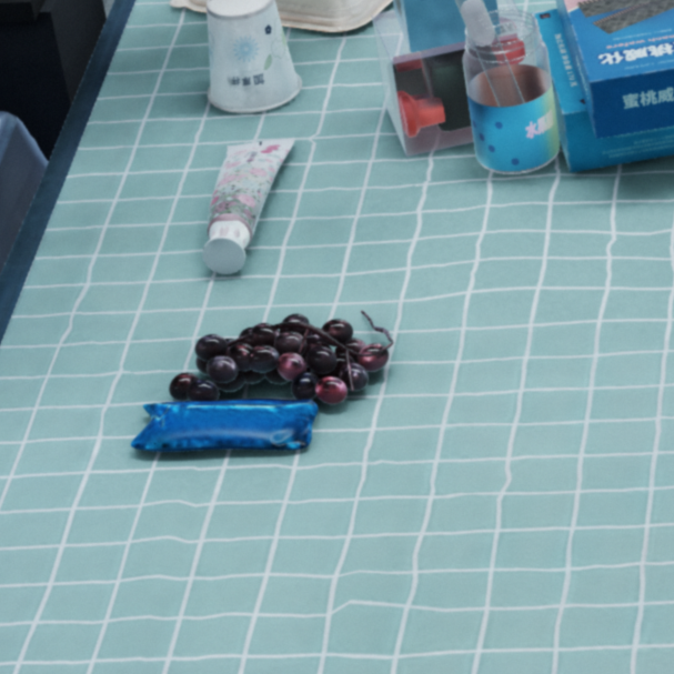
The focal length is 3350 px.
What depth would a depth sensor at the camera report for the dark red grapes seen at <298, 339> (m)? Answer in a sentence.
Answer: It's 2.29 m away.
What is the true 3D distance from the floral squeeze tube seen at <240, 180> to the dark red grapes seen at <298, 339> (m)? Tell me briefly.
Answer: Looks like 0.24 m.
Determine whether pixel <295, 292> is located at a distance greater than 5 m from the camera. Return a boolean.
Answer: false
How far is pixel <258, 612> to the white paper cup seen at <234, 64> (m)? Answer in a sentence.
Answer: I'd say 0.64 m.
What's the camera-distance offset of the white paper cup seen at <234, 64> beyond the blue snack packet seen at <172, 425> (m)? Answer in a sentence.
Answer: That's about 0.35 m.
How far is the blue snack packet seen at <172, 425> located from the round container seen at <493, 77> (m)? Tell me briefly.
Answer: About 0.38 m apart.
